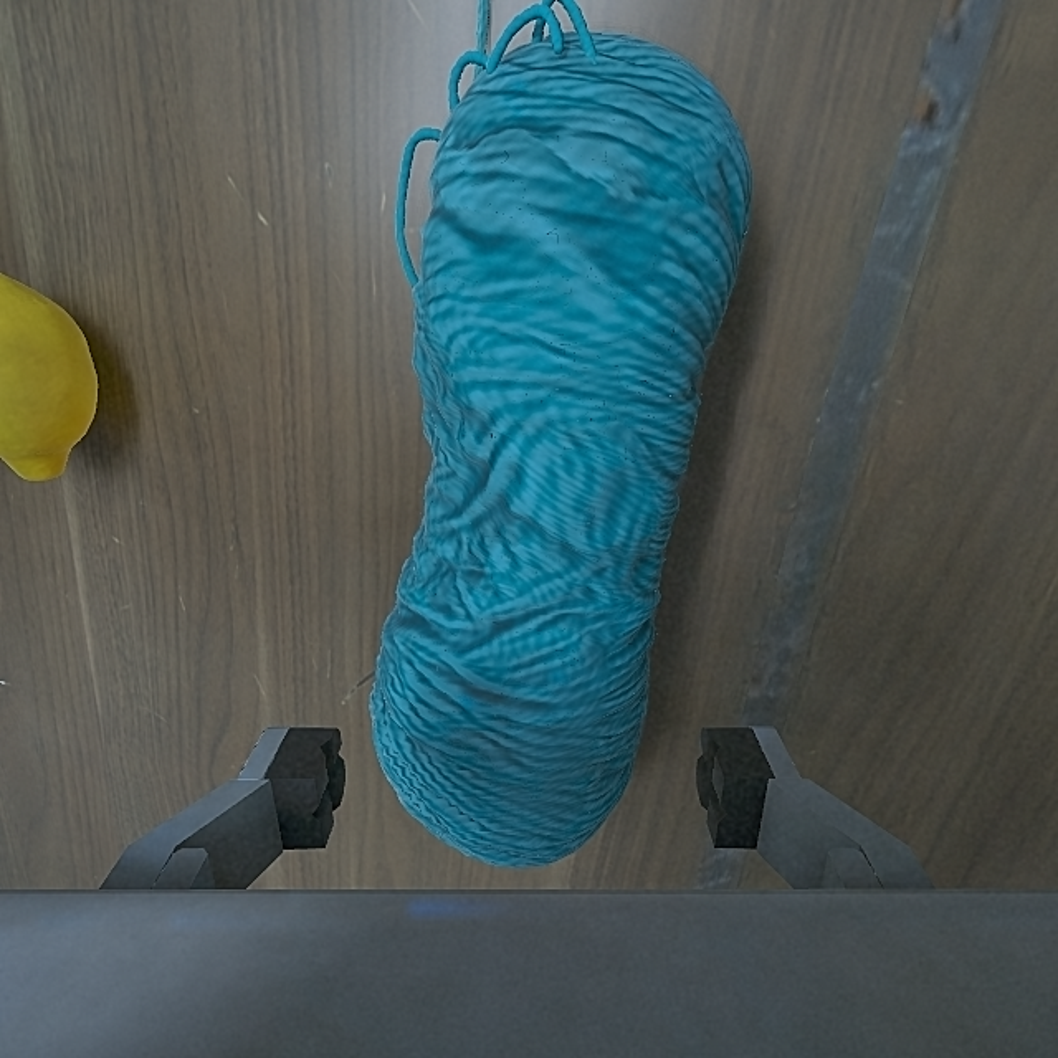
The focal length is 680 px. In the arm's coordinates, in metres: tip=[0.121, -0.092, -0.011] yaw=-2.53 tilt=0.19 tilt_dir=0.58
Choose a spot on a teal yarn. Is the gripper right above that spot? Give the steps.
Teal yarn: at (581, 437)
Going straight down, the gripper lands at: (566, 599)
Offset right in the picture ≈ 0.005 m
Offset up in the picture ≈ 0.055 m
Picture right, in the arm's axes = (cos(yaw), sin(yaw)) = (cos(-2.53), sin(-2.53)) = (-0.819, -0.574)
Picture up, in the arm's axes = (-sin(yaw), cos(yaw)) = (0.574, -0.819)
Move = offset right · picture right + offset up · picture up = 0.005 · (-0.819, -0.574) + 0.055 · (0.574, -0.819) = (0.027, -0.048) m
Target = tip + move = (0.121, -0.092) + (0.027, -0.048) = (0.148, -0.140) m
Distance to move = √(0.027² + (-0.048)²) = 0.055 m
Lined up (within 0.02 m)? 0.055 ≥ 0.02, so no
